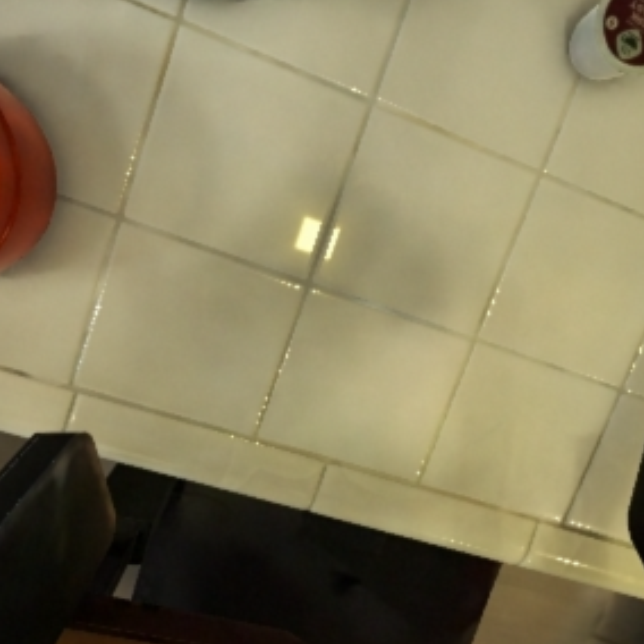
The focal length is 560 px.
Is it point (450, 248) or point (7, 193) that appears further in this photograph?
point (450, 248)

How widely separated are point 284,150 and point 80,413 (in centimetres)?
19.7

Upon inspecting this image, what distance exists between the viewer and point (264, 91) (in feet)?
1.04

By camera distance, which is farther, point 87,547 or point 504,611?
point 504,611

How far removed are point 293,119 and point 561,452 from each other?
27.7cm

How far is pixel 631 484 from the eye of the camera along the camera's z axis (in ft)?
1.23

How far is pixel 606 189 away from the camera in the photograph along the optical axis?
0.33 m

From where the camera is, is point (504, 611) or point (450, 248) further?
point (504, 611)

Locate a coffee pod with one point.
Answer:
(613, 30)

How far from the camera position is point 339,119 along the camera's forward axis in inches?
12.69

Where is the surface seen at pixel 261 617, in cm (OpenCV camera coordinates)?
(-10.2, 54.1, 105.1)

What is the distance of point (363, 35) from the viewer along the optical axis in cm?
31.3

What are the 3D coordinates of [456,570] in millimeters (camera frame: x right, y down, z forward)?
(264, 473, 1050)

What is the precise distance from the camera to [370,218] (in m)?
0.33

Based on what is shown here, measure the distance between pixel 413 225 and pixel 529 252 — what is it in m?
0.08

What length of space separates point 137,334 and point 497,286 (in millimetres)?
221

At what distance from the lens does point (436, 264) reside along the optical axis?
0.34 m

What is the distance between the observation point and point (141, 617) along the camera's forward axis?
583mm
